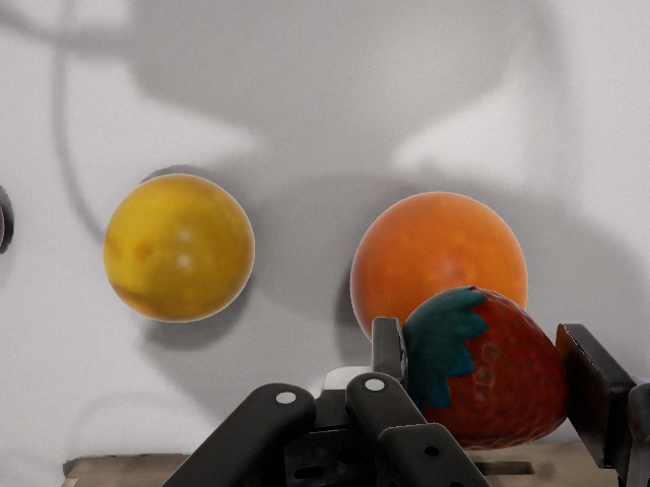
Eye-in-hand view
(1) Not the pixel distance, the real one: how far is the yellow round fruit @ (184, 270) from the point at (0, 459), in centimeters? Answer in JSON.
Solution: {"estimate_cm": 18.8}
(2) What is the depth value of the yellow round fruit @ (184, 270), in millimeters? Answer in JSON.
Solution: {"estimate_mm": 210}
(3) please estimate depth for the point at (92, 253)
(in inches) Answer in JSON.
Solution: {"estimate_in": 10.6}
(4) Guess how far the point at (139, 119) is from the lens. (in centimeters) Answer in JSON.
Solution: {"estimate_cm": 25.1}
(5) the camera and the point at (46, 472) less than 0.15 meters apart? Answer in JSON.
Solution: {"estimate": false}
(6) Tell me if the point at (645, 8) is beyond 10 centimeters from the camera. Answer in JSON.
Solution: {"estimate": true}
